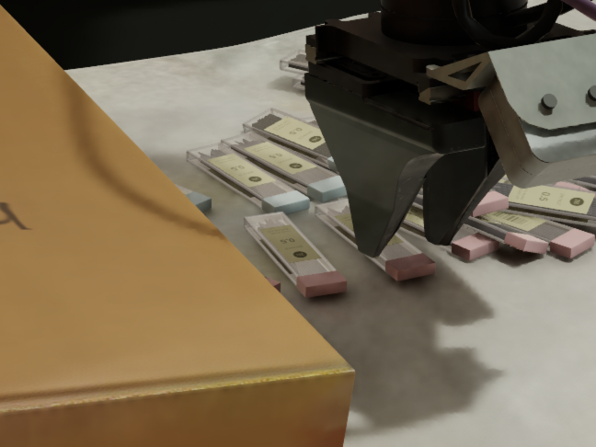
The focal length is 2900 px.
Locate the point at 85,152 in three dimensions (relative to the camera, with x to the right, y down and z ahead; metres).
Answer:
(-0.080, -0.027, 1.095)

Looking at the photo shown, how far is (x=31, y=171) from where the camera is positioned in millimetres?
1073

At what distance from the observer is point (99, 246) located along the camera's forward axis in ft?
3.364

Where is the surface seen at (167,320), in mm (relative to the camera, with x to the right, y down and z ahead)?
(-44, 33, 983)

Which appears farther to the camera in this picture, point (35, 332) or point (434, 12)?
point (434, 12)

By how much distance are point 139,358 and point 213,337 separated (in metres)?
0.033

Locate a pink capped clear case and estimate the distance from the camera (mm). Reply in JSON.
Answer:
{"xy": [508, 236], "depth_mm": 1207}

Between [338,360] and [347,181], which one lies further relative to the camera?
[347,181]

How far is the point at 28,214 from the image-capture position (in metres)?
1.040

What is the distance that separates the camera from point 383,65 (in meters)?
1.110

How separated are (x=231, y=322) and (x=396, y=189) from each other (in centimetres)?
16.9

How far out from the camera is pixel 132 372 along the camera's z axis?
3.103ft

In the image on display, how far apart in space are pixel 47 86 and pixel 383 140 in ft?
0.444

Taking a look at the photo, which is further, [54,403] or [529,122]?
[529,122]

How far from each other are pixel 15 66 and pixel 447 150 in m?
0.188

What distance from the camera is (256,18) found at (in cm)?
256.7

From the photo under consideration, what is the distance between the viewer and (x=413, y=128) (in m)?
1.094

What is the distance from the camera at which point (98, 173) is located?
108.0 cm
